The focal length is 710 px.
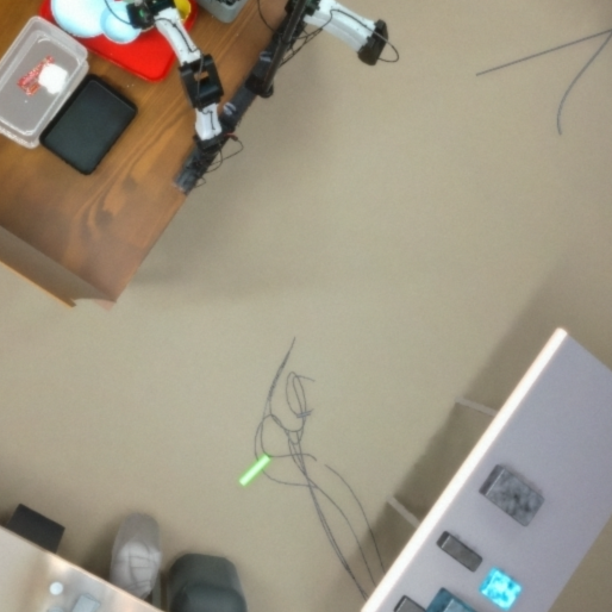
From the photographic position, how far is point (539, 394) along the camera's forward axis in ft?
8.316

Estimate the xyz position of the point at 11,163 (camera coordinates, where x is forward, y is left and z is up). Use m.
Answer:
(2.125, 0.884, 0.427)

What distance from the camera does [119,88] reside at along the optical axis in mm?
2184

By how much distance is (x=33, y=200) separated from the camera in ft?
7.026

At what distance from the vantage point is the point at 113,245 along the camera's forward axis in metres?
2.195

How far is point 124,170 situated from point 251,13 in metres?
0.649

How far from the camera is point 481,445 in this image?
249.2cm

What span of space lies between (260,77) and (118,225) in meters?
0.647

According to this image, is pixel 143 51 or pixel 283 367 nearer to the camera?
pixel 143 51

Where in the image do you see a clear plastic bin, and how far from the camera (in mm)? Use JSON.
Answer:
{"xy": [49, 39], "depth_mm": 2127}

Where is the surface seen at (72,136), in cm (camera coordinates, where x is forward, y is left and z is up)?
(215.5, 71.2, 51.7)

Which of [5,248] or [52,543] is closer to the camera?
[5,248]

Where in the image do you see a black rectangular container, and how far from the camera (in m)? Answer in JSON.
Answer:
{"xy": [79, 137], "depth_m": 2.160}

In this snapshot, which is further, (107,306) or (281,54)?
(107,306)

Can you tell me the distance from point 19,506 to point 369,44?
218.8 cm

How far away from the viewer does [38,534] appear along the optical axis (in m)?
2.709

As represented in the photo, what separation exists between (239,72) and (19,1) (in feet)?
2.245

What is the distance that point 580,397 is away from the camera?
2.568 metres

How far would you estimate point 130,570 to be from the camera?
8.358 ft
